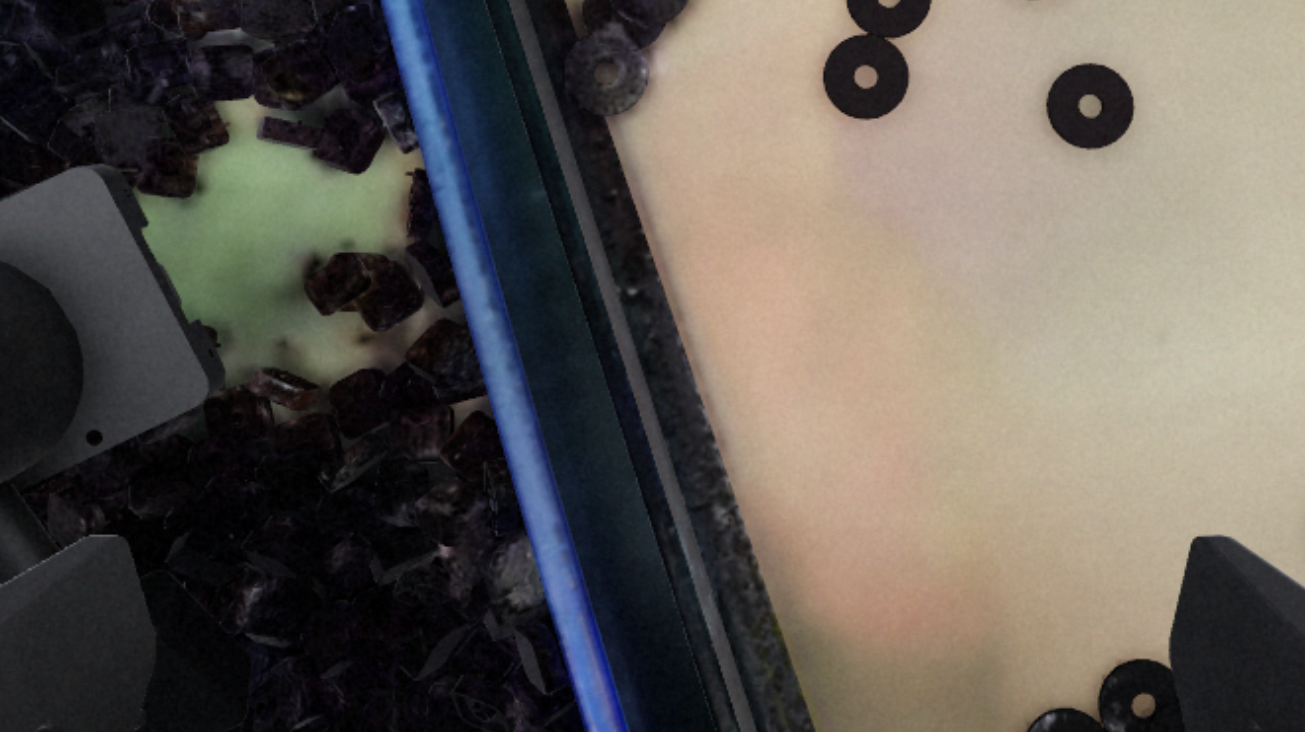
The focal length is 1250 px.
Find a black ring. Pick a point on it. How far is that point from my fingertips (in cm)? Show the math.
Where the fingertips would meet: pixel (661, 588), depth ≈ 10.8 cm
Black ring: pixel (1069, 121), depth ≈ 42.5 cm
Ahead = object depth − fingertip depth = 42.5 − 10.8 = 31.7 cm
Right of the fingertips ≈ 12.2 cm
Down from the fingertips ≈ -5.8 cm
Straight-line distance = √(ahead² + right² + down²) = √(31.7² + 12.2² + (-5.8)²) = 34.5 cm
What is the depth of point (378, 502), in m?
0.40
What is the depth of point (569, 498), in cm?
42.5
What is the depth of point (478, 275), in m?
0.39
